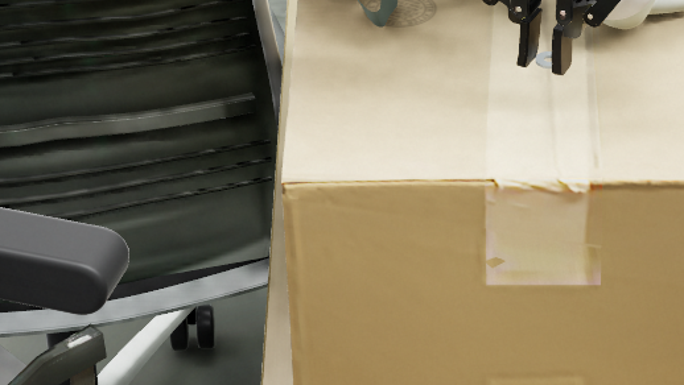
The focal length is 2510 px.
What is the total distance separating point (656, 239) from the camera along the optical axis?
167.1 cm

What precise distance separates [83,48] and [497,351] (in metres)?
0.682

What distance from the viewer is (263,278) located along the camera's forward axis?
2379 mm

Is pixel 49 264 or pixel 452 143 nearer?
pixel 49 264

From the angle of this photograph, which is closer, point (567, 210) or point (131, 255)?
point (567, 210)

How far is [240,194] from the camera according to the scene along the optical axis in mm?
2360

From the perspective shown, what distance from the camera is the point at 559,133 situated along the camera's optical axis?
1.694m

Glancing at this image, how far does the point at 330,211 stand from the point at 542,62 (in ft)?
0.578

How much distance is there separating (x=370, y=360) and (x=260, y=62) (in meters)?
0.639

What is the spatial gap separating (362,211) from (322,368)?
135 mm

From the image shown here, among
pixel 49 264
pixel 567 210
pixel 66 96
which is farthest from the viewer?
pixel 66 96

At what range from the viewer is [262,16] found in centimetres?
223.5

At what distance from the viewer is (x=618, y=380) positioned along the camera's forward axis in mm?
1739

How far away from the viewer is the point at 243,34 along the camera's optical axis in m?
2.296

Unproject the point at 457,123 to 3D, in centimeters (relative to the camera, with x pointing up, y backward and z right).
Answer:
(4.7, -170.9, 7.9)

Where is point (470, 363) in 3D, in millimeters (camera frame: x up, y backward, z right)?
(-118, -1735, 89)

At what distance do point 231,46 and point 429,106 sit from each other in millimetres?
603

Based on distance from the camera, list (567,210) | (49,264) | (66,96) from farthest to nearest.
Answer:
(66,96)
(567,210)
(49,264)

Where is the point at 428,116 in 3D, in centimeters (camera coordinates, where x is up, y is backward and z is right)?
(5.2, -171.7, 5.9)

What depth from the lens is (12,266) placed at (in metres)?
1.121

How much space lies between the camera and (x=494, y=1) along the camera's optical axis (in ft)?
5.495

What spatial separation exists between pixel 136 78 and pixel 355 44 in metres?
0.537

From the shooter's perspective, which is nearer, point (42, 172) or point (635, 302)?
point (635, 302)
